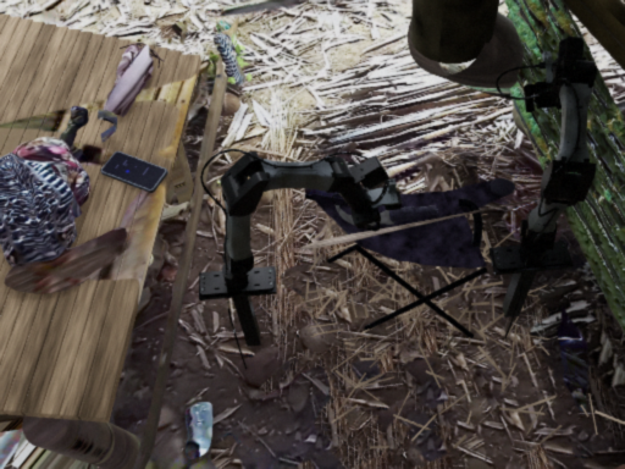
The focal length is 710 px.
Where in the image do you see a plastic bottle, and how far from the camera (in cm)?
(203, 414), 213.4 cm

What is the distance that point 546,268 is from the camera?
1.917 metres

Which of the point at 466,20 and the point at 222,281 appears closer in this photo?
the point at 466,20

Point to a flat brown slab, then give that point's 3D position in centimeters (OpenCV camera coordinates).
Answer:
(40,276), at (-64.6, 10.0, 169.7)

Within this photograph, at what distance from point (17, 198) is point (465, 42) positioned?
1102 millimetres

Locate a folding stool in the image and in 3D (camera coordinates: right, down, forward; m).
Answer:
[442,242], at (0.361, 0.022, 1.984)

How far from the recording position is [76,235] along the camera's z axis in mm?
1775

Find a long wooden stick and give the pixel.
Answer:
[335, 239]

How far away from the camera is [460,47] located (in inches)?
64.13

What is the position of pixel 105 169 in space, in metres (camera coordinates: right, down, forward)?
(-0.544, -0.172, 1.875)

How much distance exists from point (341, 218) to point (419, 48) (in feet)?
1.791

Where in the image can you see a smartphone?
[121,164]

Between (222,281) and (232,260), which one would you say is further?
(222,281)

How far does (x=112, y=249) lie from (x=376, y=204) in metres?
0.664

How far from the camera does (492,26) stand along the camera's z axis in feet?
5.360

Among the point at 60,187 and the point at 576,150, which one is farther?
the point at 60,187

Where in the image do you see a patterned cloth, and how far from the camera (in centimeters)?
[29, 211], 167.4 centimeters

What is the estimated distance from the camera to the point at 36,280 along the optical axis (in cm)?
169.2

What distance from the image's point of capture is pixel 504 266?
1915 mm

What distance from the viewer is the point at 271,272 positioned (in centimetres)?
194.5

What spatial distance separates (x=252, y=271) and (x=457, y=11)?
85.7cm

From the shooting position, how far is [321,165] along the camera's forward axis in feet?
5.499

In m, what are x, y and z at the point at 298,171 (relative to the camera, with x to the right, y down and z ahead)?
(-0.032, -0.144, 1.635)
